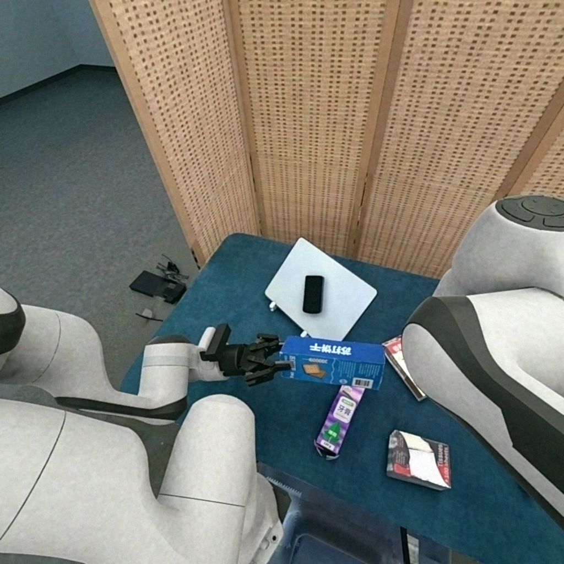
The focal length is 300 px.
Find the distance between the purple long box at (x=345, y=408) and the camera.
A) 72.8 centimetres B) 19.7 centimetres C) 140.2 centimetres D) 37.8 centimetres

A

Determine whether the blue cookie box at (x=352, y=367) is positioned farther from the camera than the spot at pixel (x=351, y=267).
A) Yes B) No

B

From the camera's point of view, is the spot at pixel (x=86, y=375) or the black rectangular block at (x=316, y=292) farther away?
A) the black rectangular block at (x=316, y=292) B) the spot at pixel (x=86, y=375)

A

